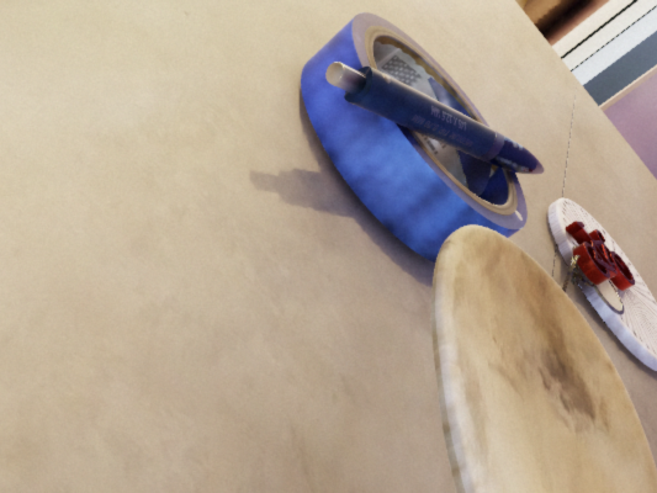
(1) camera to the blue pen at (443, 125) distance pls
Solution: 24.7 cm
(2) How far are the cream oval tag at (610, 295) and the blue pen at (443, 125) from each other?
Solution: 17.7 cm
(3) I want to know how far the cream oval tag at (610, 295) is from the camera.
Solution: 38.0 cm
(4) Tell me if the surface at (136, 162) is nearer to the camera than 8 cm. Yes or no?
Solution: no
(5) Which of the surface at (391, 178) or the surface at (566, 170) is the shorter distance from the camera?
Solution: the surface at (391, 178)
(6) The surface at (131, 345) and the surface at (451, 417): which one is nearer to the camera?
Solution: the surface at (451, 417)
(7) please estimate depth for the surface at (393, 287)
Solution: 23.6 cm
(8) Range to the surface at (653, 199)?
Solution: 72.9 cm
